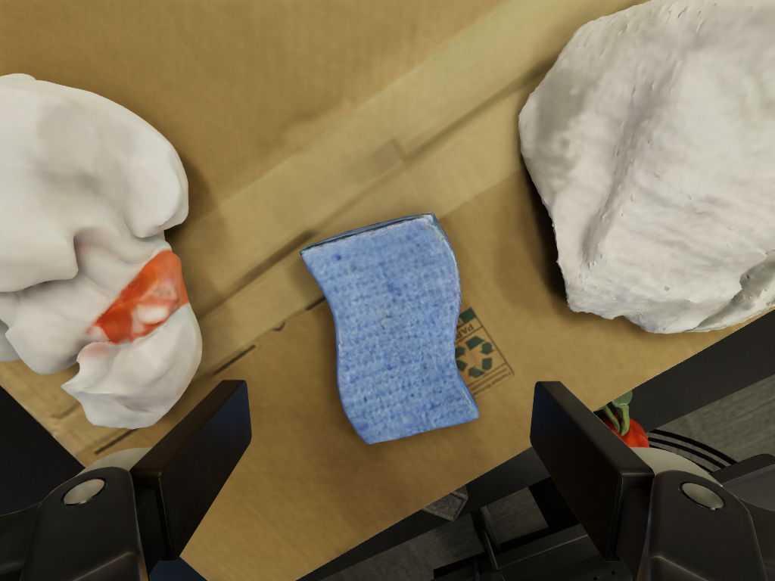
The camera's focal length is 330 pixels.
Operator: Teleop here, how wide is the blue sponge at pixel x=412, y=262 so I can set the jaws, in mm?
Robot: 64
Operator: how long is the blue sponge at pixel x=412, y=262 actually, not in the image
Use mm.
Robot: 111
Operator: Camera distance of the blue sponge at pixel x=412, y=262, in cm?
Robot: 15.2
